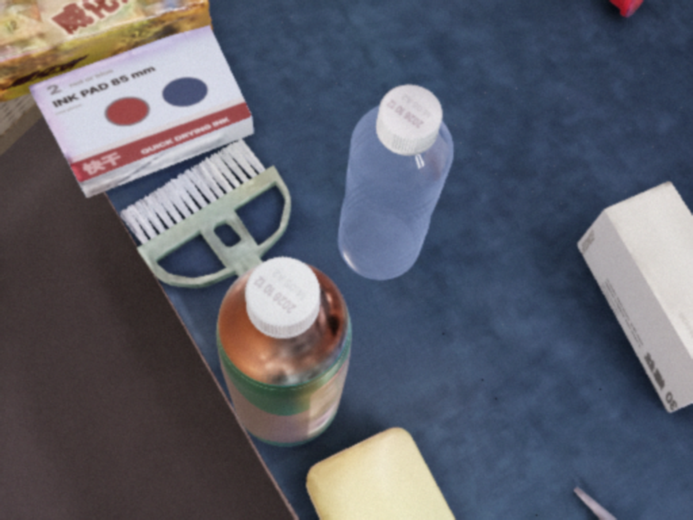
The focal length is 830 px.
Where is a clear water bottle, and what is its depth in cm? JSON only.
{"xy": [399, 213], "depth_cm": 45.8}
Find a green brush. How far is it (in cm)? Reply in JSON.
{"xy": [207, 215], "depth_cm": 56.5}
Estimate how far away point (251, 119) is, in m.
0.581
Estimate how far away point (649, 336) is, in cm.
53.0
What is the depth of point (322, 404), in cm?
42.1
